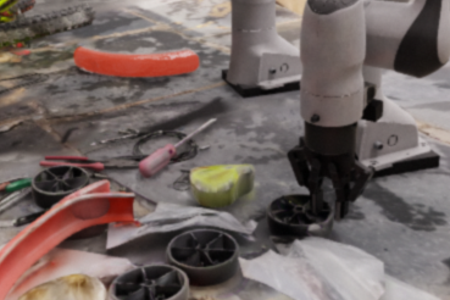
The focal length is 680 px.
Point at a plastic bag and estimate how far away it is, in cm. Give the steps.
Location: (321, 270)
Endpoints: (265, 253), (378, 298)
Size in pixels = √((378 − 265)² + (298 − 253)²) = 122 px
Actual size ≈ 15.6 cm
Depth = focal length × actual size ÷ size in pixels = 680 × 15.6 ÷ 122 = 87.0 cm
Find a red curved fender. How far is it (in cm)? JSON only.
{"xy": [15, 261], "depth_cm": 99.5}
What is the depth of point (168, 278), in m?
0.944
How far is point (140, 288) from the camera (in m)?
0.925
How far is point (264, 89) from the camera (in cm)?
168.6
